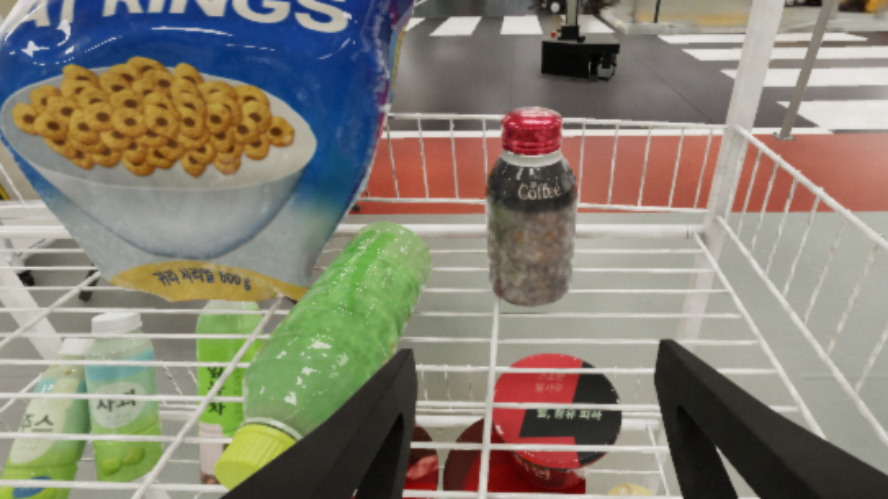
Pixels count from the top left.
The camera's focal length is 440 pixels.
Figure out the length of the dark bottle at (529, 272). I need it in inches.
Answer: 5.2 inches
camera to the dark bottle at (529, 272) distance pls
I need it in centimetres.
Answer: 28.7 centimetres
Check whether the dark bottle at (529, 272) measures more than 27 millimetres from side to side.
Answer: yep
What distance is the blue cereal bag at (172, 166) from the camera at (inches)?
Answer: 10.8 inches
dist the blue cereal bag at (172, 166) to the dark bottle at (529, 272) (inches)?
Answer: 9.2 inches
